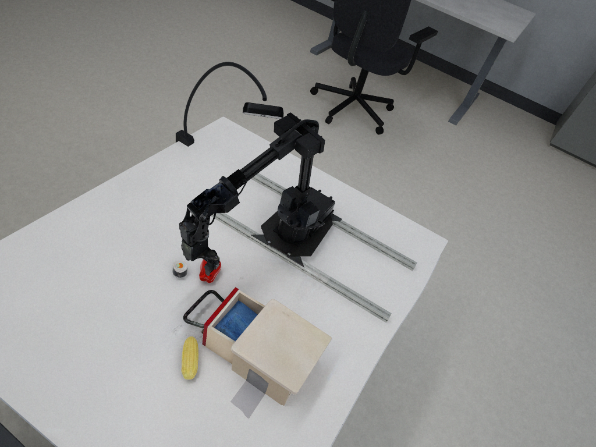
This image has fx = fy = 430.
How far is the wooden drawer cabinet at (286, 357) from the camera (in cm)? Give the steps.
True span ≈ 15.7 cm
Opposite edges: (244, 330), (310, 373)
Span in the image = √((310 − 244)² + (373 − 330)²) = 79 px
Depth = focal length × true span ÷ span in the image = 430 × 15.7 ÷ 79 = 85.5 cm
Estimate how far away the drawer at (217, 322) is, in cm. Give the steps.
True span ≈ 14.2 cm
Opposite edges: (203, 345), (239, 289)
Span in the image = √((239 − 203)² + (345 − 289)²) = 67 px
Depth = focal length × true span ÷ span in the image = 430 × 14.2 ÷ 67 = 91.1 cm
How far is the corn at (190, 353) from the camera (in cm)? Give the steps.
True span ≈ 9.0 cm
Opposite edges: (189, 379), (191, 336)
Span in the image = √((191 − 189)² + (379 − 336)²) = 43 px
Depth = focal length × true span ÷ span in the image = 430 × 9.0 ÷ 43 = 90.0 cm
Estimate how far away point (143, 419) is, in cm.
82.2
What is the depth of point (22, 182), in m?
2.075
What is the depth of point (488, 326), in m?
2.066
